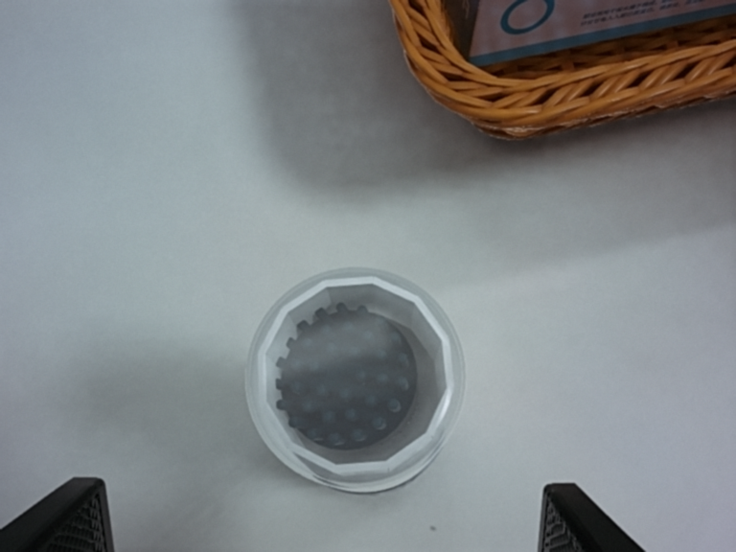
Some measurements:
Question: am I lined up on the surface at (563, 96) to within 40 mm
Answer: Nope.

Question: the move, not forward, that aims the claw at the surface at (484, 126)?
Answer: Needs 57 mm right and 49 mm up to point at the surface at (484, 126).

Question: What depth does the camera see the surface at (358, 146) at?
Answer: It's 301 mm away.

Question: My fingers vs the surface at (358, 146): how far apart, left to right?
Answer: Roughly 4 mm right for the surface at (358, 146).

Question: How far in front of the end effector tip, along its axis, is the surface at (563, 96)?
Answer: 104 mm or so.

Question: For alignment with the surface at (358, 146), how much vertical motion in the tool frame does the gripper need?
Answer: 40 mm up.

